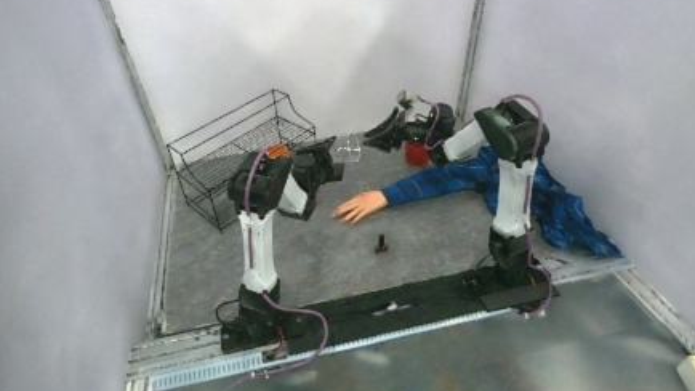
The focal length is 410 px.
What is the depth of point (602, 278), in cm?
100.2
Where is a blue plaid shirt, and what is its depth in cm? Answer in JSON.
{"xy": [567, 233], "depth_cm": 105.1}
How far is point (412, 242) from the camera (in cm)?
115.3
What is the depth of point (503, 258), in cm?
95.1
